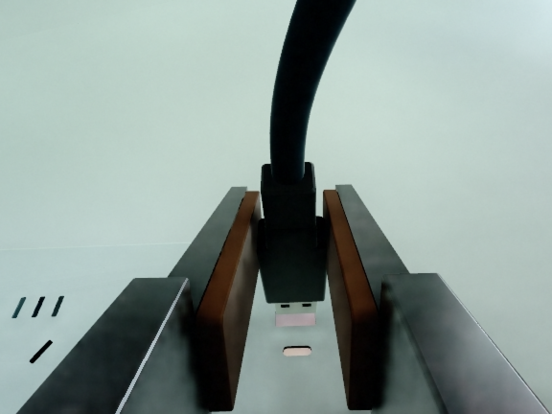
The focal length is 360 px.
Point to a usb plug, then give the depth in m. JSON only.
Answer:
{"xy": [284, 257], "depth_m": 0.076}

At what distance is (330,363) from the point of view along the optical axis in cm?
10.2

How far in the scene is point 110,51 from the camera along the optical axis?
0.237m

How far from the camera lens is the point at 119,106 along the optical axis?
0.643 ft

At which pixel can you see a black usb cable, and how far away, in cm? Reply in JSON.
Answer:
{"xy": [305, 26], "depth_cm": 3.8}

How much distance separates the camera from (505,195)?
140 mm

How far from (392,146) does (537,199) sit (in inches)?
2.43

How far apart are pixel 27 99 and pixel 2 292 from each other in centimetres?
12.8

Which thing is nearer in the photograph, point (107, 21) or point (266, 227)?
point (266, 227)

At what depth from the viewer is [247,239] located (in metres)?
0.062

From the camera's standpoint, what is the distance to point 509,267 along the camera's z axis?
119 millimetres

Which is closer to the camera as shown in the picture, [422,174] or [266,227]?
[266,227]

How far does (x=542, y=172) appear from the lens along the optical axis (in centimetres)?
14.6

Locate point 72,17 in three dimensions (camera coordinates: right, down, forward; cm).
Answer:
(-15.0, -14.0, 27.4)

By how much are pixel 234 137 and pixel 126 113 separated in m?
0.062

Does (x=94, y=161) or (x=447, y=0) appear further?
(x=447, y=0)

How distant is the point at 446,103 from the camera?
181 millimetres

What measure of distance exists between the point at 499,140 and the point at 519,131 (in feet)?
0.043

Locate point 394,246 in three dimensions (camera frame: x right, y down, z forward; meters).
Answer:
(0.043, 0.015, 0.128)
